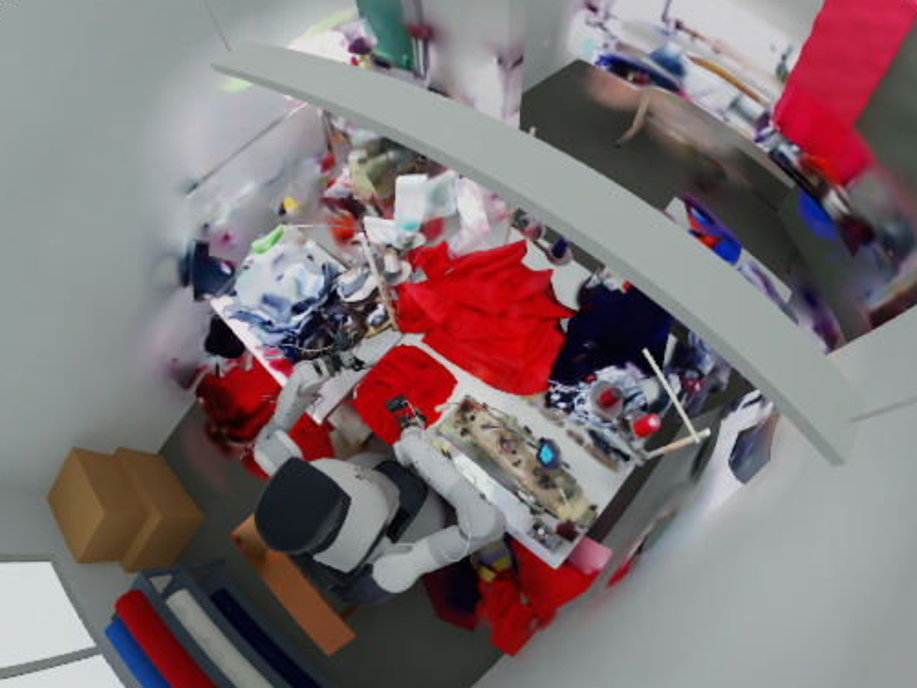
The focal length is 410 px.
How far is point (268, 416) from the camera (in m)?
2.135
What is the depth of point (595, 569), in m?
1.480
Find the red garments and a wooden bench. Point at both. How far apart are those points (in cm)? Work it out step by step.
Red garments: at (478, 286), depth ≈ 146.7 cm
Wooden bench: at (302, 597), depth ≈ 159.4 cm
Gap in the image plane ≈ 151.2 cm
Depth gap = 159.4 - 146.7 = 12.7 cm
Distance = √(gap in the image plane² + depth gap²) = √(151.2² + 12.7²) = 151.7 cm
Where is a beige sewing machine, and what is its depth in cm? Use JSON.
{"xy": [515, 469], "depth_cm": 125.0}
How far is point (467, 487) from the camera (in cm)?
106.3
